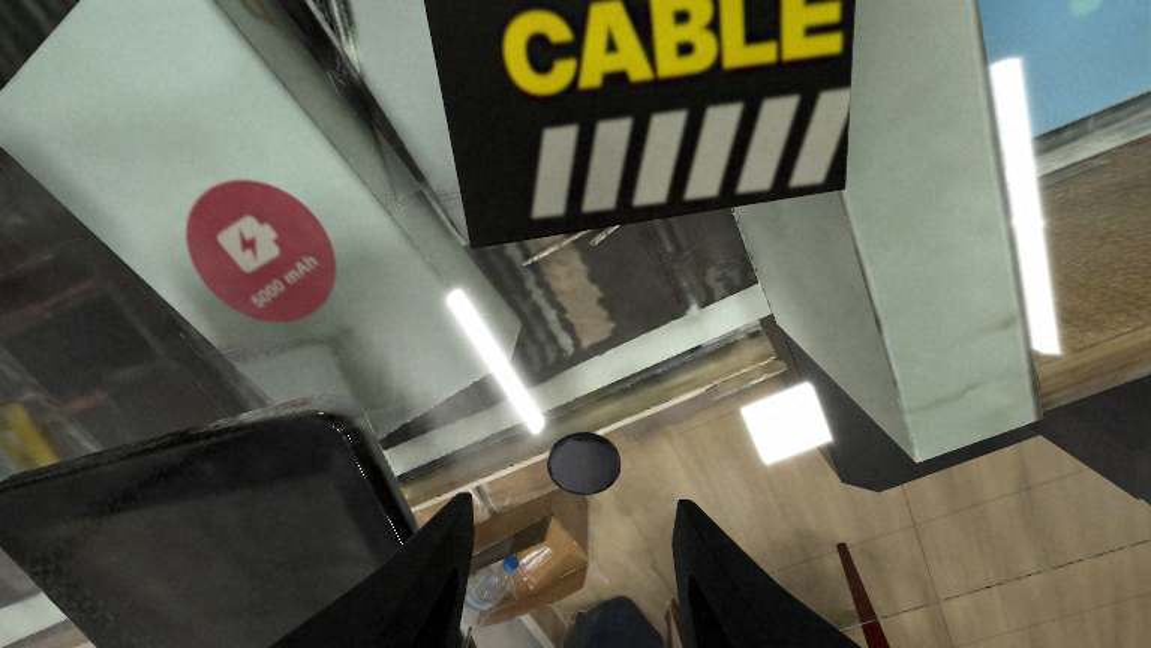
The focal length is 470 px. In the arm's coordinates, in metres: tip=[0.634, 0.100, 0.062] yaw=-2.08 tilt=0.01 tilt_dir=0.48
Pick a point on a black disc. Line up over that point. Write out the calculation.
Black disc: pixel (591, 461)
Spot straight below the gripper: (575, 460)
Gap right in the image ≈ 0.004 m
Gap up in the image ≈ 0.000 m
Image right, in the arm's axes = (cos(yaw), sin(yaw)) = (cos(-2.08), sin(-2.08)) = (-0.487, -0.873)
Image up, in the arm's axes = (-sin(yaw), cos(yaw)) = (0.873, -0.487)
Move = gap right × image right + gap up × image up = 0.004 × (-0.487, -0.873) + 0.000 × (0.873, -0.487) = (-0.002, -0.003) m
New position = tip + move = (0.634, 0.100) + (-0.002, -0.003) = (0.632, 0.097) m
Length of the move = √((-0.002)² + (-0.003)²) = 0.004 m
Lined up to begin with (within 0.02 m)? 0.004 < 0.02, so yes
